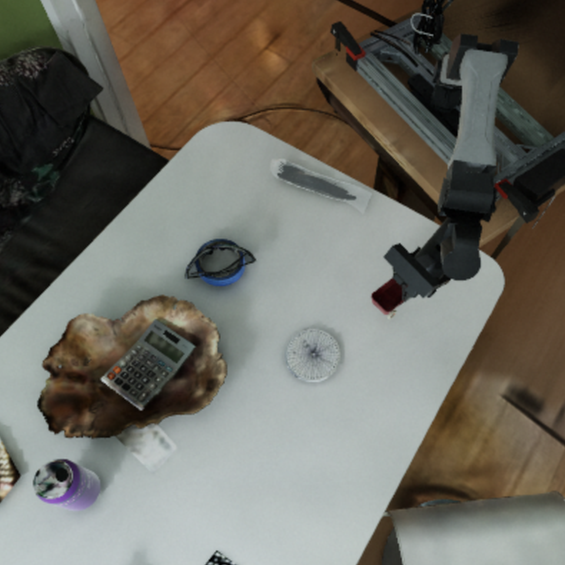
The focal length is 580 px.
Camera distance of the purple soda can at pixel (69, 492)? Answer in a sentence. The distance between the lens and the purple soda can at pixel (69, 492) is 86.2 centimeters.
Camera distance of the grey calculator? Answer in a sentence. The distance between the lens and the grey calculator is 103.6 centimeters.
Camera distance of the brown wooden bowl at pixel (82, 408)? Answer in a sentence. The distance between the lens and the brown wooden bowl at pixel (82, 408) is 98.4 centimeters.
Can you estimate how long the grey calculator is? Answer in a sentence. Measured along its longest side, the grey calculator is about 14.2 centimeters.
